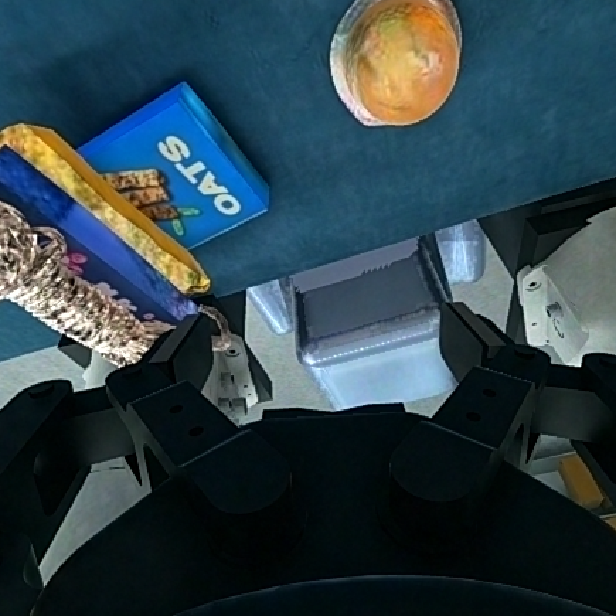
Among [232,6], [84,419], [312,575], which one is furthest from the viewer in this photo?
[232,6]

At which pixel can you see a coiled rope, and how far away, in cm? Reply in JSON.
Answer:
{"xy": [19, 266], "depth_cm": 20.9}

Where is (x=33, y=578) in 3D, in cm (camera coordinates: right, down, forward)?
(-4.4, 4.2, 7.1)

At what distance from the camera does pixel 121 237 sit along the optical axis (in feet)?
0.900

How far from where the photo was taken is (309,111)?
0.280 m

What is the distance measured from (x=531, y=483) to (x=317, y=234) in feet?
1.064

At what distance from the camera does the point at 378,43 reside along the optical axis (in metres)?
0.215

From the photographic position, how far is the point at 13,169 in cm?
21.7

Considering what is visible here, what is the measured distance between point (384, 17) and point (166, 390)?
240mm

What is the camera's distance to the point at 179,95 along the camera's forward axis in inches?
9.53

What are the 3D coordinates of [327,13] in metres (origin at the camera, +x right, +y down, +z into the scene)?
(0.013, -0.188, 0.232)

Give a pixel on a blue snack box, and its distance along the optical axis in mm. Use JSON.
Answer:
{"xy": [181, 142], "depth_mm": 256}

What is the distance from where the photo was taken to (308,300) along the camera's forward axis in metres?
0.536

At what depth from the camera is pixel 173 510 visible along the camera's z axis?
6.7 cm

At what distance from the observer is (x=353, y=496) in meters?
0.067

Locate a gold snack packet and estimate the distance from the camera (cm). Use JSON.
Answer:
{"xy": [88, 193], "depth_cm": 25.3}

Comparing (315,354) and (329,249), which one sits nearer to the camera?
(329,249)

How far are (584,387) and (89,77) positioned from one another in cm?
31.6

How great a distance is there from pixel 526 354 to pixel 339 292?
43.0 cm

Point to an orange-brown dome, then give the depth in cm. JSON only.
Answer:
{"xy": [417, 46], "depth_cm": 21.0}

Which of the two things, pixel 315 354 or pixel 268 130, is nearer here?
pixel 268 130
